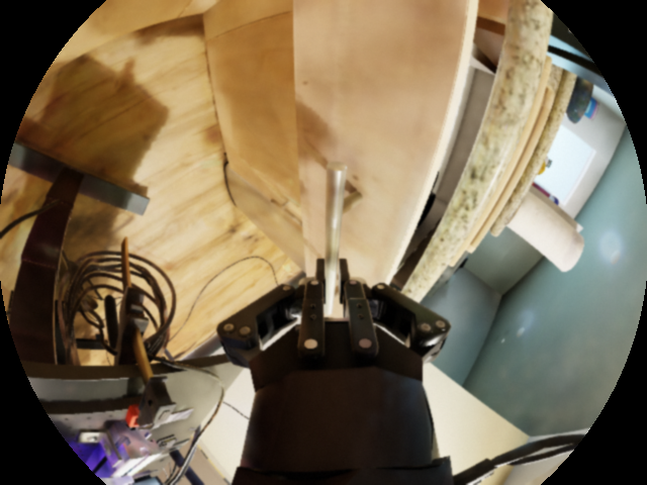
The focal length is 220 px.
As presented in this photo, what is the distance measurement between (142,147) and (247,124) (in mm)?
415

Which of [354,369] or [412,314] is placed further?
[412,314]

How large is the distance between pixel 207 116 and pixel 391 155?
2.651 ft

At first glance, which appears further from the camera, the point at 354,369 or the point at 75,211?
the point at 75,211

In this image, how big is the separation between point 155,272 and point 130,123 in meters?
0.66

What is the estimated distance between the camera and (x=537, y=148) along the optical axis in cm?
35.7

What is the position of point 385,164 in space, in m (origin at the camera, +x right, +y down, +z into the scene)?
(0.039, -0.049, 0.130)

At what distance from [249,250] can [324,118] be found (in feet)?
3.90

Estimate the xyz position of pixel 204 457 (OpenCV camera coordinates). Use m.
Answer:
(-0.773, 1.397, 0.824)

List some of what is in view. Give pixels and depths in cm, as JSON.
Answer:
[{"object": "paper towel roll", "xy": [548, 224], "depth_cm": 42.5}, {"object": "cord", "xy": [196, 441], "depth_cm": 19.4}]

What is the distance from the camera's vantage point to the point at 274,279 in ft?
5.32

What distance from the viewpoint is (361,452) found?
35mm

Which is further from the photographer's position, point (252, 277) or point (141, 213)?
point (252, 277)

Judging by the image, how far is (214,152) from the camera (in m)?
0.76

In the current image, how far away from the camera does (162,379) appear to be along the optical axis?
0.402 feet

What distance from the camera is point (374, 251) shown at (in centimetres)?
18.6

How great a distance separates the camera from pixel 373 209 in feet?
0.53

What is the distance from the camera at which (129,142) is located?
48.5cm
